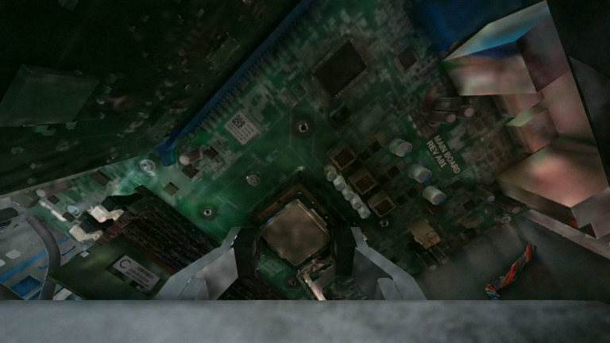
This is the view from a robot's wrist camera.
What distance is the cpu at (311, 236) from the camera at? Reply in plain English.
I'd estimate 10 cm.
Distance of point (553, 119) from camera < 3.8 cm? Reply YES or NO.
NO
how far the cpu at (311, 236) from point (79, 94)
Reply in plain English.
They're about 9 cm apart.
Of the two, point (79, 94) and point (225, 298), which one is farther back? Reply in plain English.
Point (225, 298) is the farther one.
